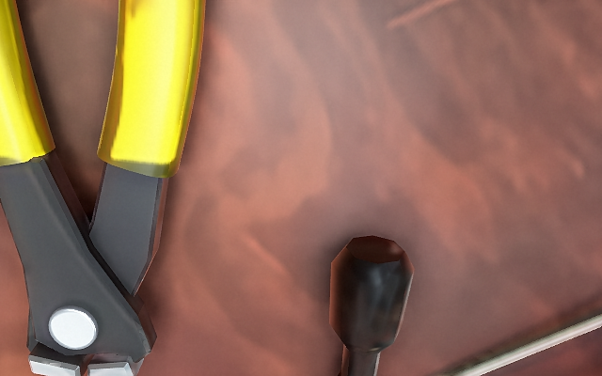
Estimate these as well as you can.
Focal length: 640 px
> Which of point (351, 355) and point (139, 57) is at the front, depth-wise?
Point (139, 57)
> what's the real distance point (139, 57) to point (351, 355)
About 0.078 m
> If I'm looking through this camera, how far away is point (36, 142)?
About 0.125 m
